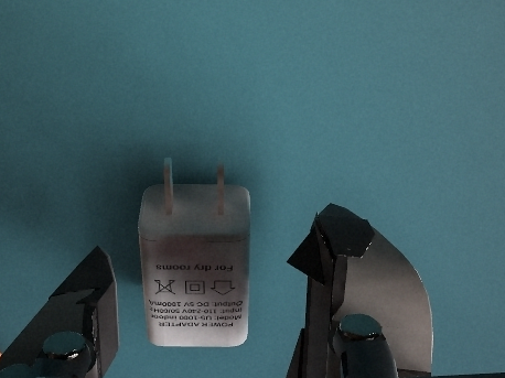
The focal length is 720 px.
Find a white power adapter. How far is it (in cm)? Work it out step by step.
Pixel: (213, 270)
Opposite edges: (192, 345), (195, 184)
Apparent size = √((195 − 192)² + (345 − 184)²) = 161 px
Real size ≈ 4.6 cm
Distance from the camera = focal length × real size / apparent size = 720 × 4.6 / 161 = 20.6 cm
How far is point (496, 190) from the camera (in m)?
0.202
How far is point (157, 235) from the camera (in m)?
0.182
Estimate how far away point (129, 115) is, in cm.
18.9
